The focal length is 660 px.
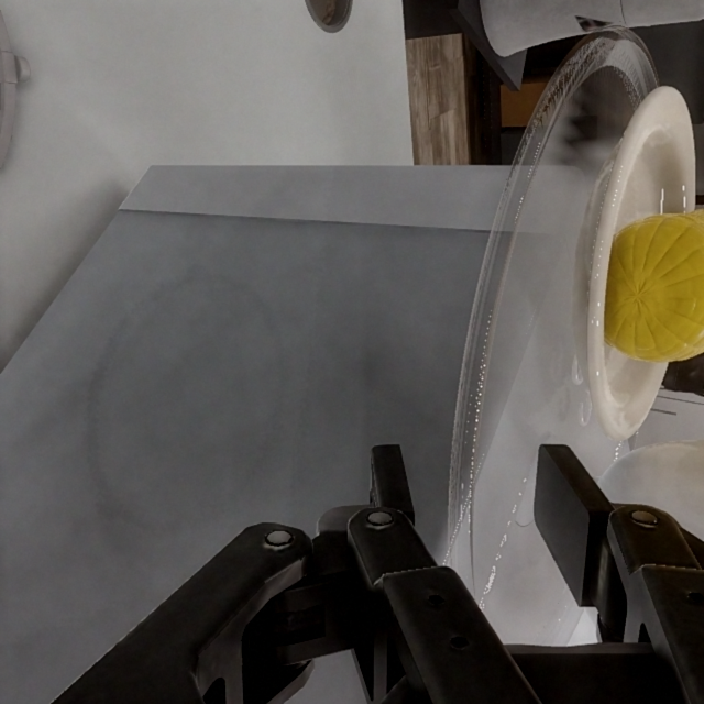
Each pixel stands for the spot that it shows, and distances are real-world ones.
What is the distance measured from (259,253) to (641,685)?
236 millimetres

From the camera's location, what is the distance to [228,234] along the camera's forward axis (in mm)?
306

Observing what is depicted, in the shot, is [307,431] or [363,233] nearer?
[307,431]

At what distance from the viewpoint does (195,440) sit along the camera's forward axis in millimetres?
244

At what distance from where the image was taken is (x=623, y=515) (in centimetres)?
12.1

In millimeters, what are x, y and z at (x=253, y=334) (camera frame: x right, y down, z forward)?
(-39, -7, 263)

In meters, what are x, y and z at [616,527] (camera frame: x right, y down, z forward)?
(0.047, 0.031, 0.118)

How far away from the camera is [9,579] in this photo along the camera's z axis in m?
0.243

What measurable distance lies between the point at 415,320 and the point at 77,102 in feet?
0.777

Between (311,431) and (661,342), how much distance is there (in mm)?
114

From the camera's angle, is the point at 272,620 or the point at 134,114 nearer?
the point at 272,620

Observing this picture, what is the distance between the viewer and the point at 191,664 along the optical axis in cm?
8.5

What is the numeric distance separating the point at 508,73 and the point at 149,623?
0.834m

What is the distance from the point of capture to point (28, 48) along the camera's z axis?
325 mm

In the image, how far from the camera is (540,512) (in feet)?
0.534

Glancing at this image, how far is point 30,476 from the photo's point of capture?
0.269 m

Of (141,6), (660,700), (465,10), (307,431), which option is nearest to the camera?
(660,700)

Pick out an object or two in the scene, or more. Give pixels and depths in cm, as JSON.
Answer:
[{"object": "cream plate", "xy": [645, 184], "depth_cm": 27.9}]
